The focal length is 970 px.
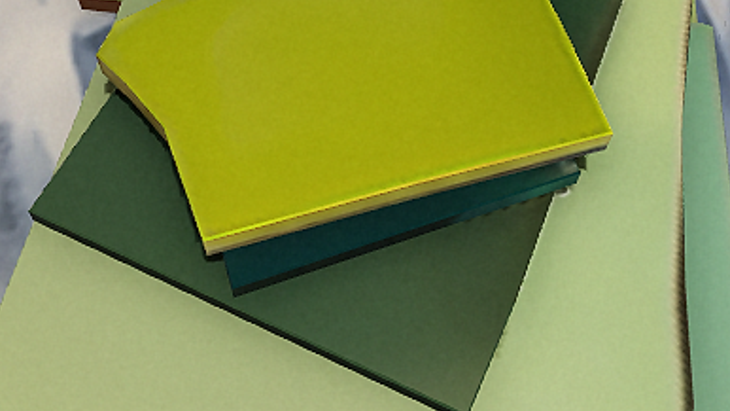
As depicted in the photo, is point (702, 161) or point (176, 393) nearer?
point (176, 393)

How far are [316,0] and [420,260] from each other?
0.142 feet

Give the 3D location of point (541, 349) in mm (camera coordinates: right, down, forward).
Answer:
(25, 20, 139)

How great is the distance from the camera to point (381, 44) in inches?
5.78

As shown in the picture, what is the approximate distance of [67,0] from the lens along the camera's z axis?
191mm

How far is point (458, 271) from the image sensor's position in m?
0.140

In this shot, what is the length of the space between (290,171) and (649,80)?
0.211 ft

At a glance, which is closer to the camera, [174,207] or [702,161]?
[174,207]

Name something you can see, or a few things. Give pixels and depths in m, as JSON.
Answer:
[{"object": "dark green square", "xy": [403, 334], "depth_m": 0.135}, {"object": "yellow-green tile", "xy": [235, 97], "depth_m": 0.142}, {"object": "dark teal square tile", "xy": [301, 245], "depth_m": 0.137}]

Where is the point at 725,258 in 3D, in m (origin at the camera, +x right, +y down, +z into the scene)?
(0.058, 0.009, 0.156)

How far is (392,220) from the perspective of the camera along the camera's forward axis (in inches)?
5.48

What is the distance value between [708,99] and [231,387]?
0.097 meters

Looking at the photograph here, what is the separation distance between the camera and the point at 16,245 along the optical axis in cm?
16.8

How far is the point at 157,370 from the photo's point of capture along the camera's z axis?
0.446 feet

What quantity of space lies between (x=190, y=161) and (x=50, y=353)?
0.108ft

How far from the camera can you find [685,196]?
16.1 centimetres

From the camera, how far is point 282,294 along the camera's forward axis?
0.451 feet
